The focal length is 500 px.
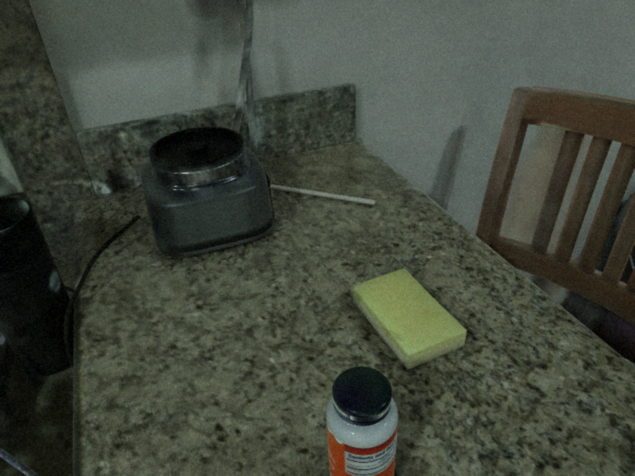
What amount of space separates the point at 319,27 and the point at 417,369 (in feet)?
1.907

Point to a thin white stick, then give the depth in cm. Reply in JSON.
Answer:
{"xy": [295, 190], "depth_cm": 77.4}

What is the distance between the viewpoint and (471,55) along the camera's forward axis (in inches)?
37.39

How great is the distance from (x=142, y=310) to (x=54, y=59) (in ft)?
1.282

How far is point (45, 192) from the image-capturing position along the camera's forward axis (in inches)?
30.19

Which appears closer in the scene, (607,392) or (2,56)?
(607,392)

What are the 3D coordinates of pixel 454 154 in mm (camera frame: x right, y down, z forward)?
(290, -176, 1061)

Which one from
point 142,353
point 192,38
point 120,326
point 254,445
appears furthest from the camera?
point 192,38

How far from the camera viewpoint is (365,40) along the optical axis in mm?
854

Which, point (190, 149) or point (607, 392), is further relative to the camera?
point (190, 149)

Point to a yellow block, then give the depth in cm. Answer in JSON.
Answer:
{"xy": [386, 311], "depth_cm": 51.8}

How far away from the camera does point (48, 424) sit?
1.910ft

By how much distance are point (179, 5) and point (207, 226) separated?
33.8cm

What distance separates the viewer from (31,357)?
61.8 centimetres

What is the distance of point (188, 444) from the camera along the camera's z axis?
0.427m

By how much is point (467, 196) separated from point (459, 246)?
0.534 meters

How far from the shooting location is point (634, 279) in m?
0.891

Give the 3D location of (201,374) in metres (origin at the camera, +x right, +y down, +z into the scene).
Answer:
(-0.113, 0.133, 0.489)

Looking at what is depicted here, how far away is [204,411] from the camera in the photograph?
0.453m

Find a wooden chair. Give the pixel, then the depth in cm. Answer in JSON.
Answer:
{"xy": [574, 277], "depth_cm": 96.9}
